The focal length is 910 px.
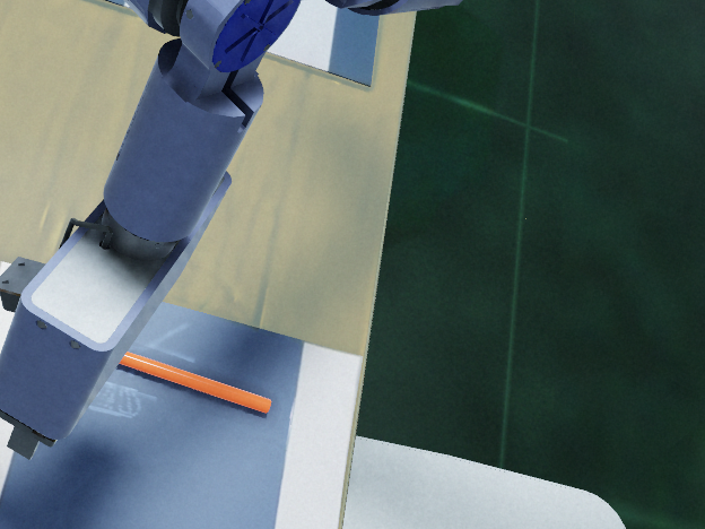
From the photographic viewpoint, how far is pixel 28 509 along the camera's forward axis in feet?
2.08

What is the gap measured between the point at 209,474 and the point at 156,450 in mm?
45

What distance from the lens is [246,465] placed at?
0.70m

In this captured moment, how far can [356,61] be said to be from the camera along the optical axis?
3.011ft

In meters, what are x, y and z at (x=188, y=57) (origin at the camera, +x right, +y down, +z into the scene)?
(-0.065, -0.081, 0.358)

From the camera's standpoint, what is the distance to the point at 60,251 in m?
0.41

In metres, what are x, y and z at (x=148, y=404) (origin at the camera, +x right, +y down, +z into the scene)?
(-0.158, 0.108, 0.697)

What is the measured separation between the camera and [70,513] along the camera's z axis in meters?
0.64

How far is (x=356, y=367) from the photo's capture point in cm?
77.6

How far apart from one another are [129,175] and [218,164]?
0.133ft

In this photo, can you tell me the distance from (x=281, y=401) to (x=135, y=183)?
37.4 centimetres

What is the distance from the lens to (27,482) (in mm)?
640

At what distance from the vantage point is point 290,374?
75.1cm

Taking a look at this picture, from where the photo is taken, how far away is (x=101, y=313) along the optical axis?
0.40 metres

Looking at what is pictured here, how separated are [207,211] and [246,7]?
15.8 cm

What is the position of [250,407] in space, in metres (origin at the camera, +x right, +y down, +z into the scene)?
(-0.082, 0.114, 0.719)
